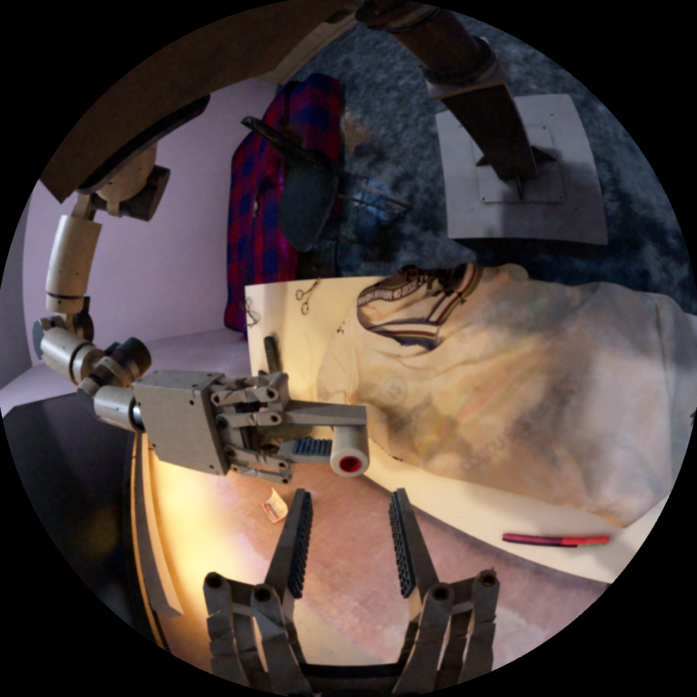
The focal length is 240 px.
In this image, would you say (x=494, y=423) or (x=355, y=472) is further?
(x=494, y=423)

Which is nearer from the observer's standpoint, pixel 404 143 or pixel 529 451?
pixel 529 451

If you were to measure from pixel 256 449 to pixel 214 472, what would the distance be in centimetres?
4.5

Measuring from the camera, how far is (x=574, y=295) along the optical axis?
5.89 inches

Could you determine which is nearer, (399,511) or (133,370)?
(399,511)

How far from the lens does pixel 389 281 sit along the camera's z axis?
319 millimetres

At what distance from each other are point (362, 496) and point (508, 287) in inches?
16.05

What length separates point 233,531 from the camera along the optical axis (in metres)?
0.286

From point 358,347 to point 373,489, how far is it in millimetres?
276

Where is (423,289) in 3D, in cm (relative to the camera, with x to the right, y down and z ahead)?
(9.1, -7.2, 27.9)

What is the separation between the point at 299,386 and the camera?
1.862 ft

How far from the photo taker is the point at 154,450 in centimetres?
16.4

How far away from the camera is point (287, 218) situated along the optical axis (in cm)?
105.0

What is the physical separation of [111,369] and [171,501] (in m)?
0.292

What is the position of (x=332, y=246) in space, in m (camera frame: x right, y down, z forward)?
(-0.095, -0.607, 1.359)

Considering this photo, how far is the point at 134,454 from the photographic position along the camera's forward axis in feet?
0.947

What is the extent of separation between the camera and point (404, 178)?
3.288 feet
